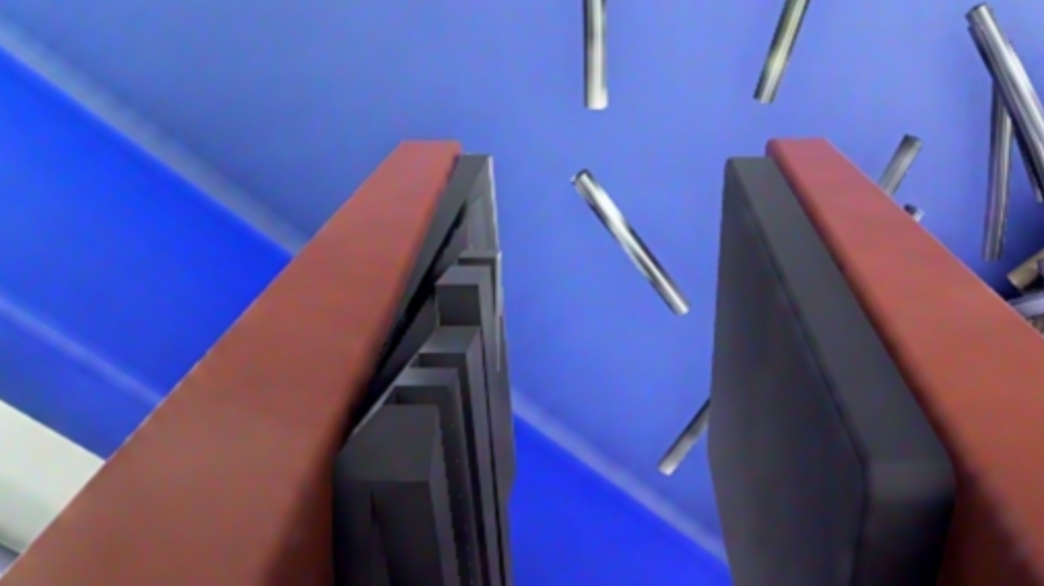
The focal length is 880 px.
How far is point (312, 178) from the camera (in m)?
0.106
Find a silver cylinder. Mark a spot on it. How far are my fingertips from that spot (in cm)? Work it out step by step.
Where the fingertips would meet: pixel (614, 317), depth ~ 6.6 cm
Silver cylinder: pixel (617, 230), depth ~ 10.8 cm
Ahead = object depth - fingertip depth = 10.8 - 6.6 = 4.2 cm
Right of the fingertips ~ 0.0 cm
Down from the fingertips ~ -1.1 cm
Total distance = sqrt(ahead**2 + right**2 + down**2) = sqrt(4.2**2 + 0.0**2 + (-1.1)**2) = 4.3 cm
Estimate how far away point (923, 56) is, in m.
0.102
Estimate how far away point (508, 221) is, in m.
0.110
